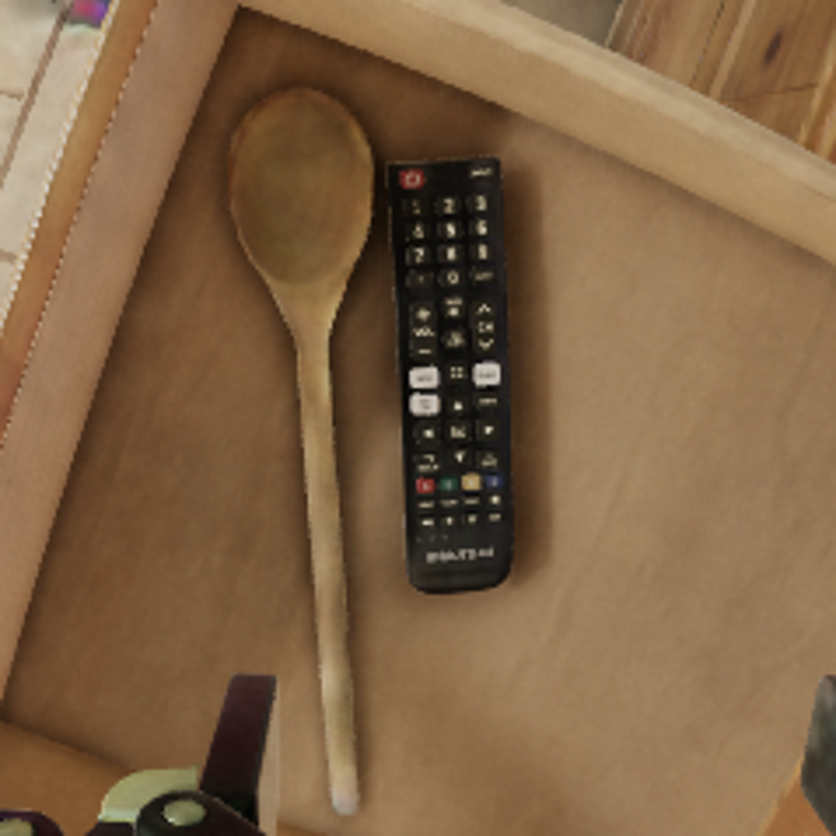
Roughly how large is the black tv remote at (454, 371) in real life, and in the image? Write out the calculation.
Real size ~ 16.8 cm
Endpoints: (443, 161), (466, 593)
Apparent size = sqrt((466 - 443)**2 + (593 - 161)**2) = 433 px
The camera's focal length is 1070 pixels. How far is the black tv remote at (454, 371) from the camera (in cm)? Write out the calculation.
Distance from the camera = focal length * real size / apparent size = 1070 * 16.8 / 433 = 41.5 cm
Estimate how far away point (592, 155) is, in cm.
39.9
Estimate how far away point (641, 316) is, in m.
0.417
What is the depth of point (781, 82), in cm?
50.2
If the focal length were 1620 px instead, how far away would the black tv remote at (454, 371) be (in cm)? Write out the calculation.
Distance from the camera = focal length * real size / apparent size = 1620 * 16.8 / 433 = 62.9 cm
